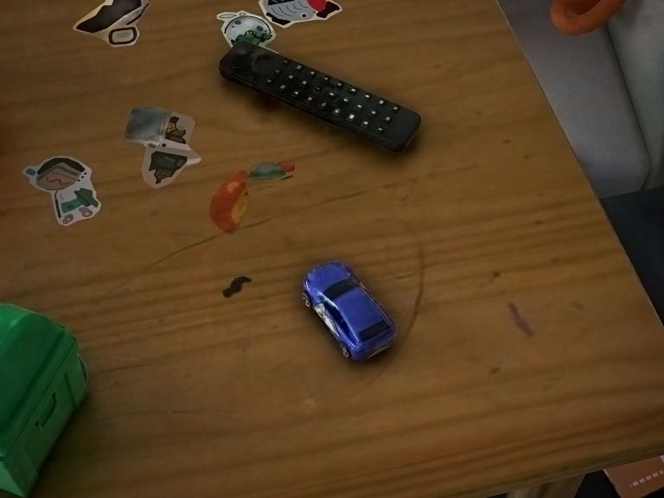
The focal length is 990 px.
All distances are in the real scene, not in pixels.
need distance pixel (494, 195) to pixel (188, 183)
Answer:
0.210 m
need distance the black remote seen at (271, 67) to pixel (58, 441)
Answer:
0.309 m
need distance pixel (276, 347) to pixel (320, 230)
Answer:
0.093 m
need distance pixel (4, 379) to pixel (97, 350)
Answer:
0.113 m
Quick one: depth of pixel (4, 379)?
Answer:
0.492 m
